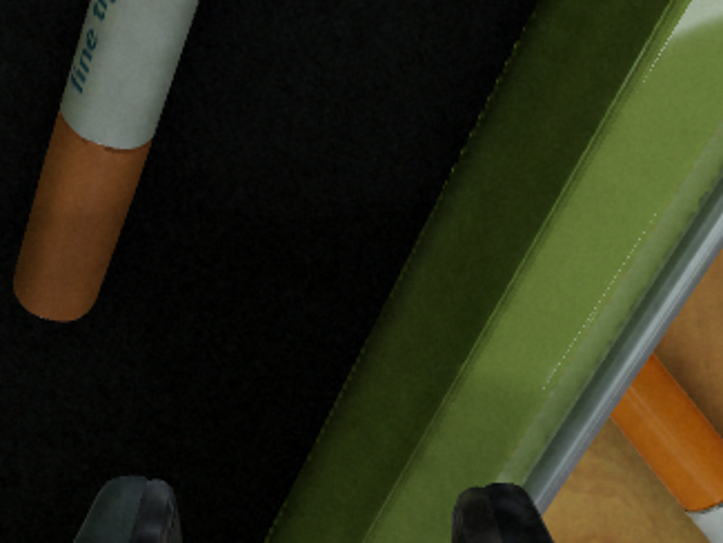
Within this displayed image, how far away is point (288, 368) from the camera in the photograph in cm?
21.3

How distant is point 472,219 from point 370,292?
1.67 inches

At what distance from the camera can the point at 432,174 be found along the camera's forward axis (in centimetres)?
19.2

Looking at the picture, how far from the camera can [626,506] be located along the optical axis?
0.251 m

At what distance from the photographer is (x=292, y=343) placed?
0.689ft

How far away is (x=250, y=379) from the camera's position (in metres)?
0.215

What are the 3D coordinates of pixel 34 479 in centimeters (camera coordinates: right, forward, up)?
(-5.4, 23.2, -3.5)

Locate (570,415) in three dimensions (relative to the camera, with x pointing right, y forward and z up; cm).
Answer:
(2.2, 14.6, -1.5)

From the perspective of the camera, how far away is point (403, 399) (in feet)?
0.531

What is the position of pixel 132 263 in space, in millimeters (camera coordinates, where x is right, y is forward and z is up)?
(-34, 205, 1)

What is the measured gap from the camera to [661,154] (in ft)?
0.403

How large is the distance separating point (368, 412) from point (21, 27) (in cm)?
6.9

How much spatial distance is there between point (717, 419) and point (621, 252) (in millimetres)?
118

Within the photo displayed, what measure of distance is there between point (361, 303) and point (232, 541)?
55mm

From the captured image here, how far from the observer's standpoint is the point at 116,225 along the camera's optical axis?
19.2cm

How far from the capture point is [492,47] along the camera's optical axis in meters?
0.181
